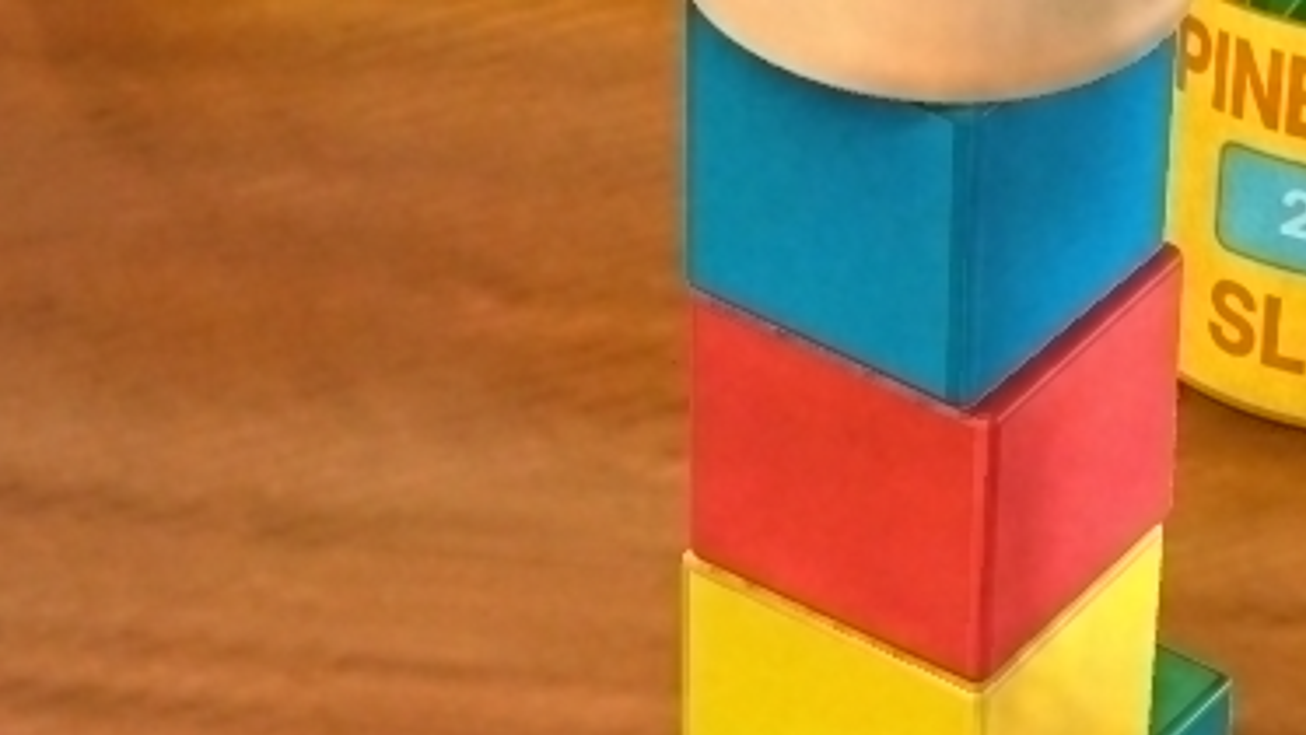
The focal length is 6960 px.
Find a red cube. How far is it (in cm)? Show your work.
Pixel: (915, 547)
Edge pixels: (689, 462), (1172, 462)
Size in the image = 1172 − 689 = 483 px
Actual size ≈ 4.1 cm
Depth = focal length × actual size / size in the image = 6960 × 4.1 / 483 = 59.1 cm
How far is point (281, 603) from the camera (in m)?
0.676
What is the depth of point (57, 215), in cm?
72.3
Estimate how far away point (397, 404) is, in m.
0.700
